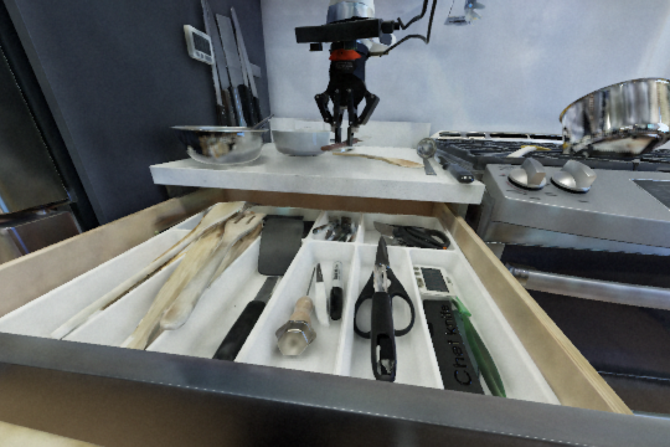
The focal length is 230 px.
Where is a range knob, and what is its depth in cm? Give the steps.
Pixel: (527, 179)
Opposite edges: (522, 188), (536, 160)
Span in pixels = sqrt((536 - 522)^2 + (188 - 160)^2) = 31 px
Actual span: about 4.8 cm
Distance from the camera = focal length * actual span / span in pixels = 230 * 4.8 / 31 = 35.6 cm
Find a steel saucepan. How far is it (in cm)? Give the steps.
Pixel: (625, 108)
Opposite edges: (614, 83), (625, 156)
Span in pixels = sqrt((625 - 614)^2 + (156 - 83)^2) = 74 px
Actual span: about 15.8 cm
Distance from the camera = focal length * actual span / span in pixels = 230 * 15.8 / 74 = 49.1 cm
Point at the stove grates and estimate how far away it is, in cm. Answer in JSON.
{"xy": [547, 160], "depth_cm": 44.6}
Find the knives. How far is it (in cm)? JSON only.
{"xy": [218, 108], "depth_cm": 66.9}
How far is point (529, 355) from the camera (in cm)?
23.6
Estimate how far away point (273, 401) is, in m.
0.132
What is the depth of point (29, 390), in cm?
15.9
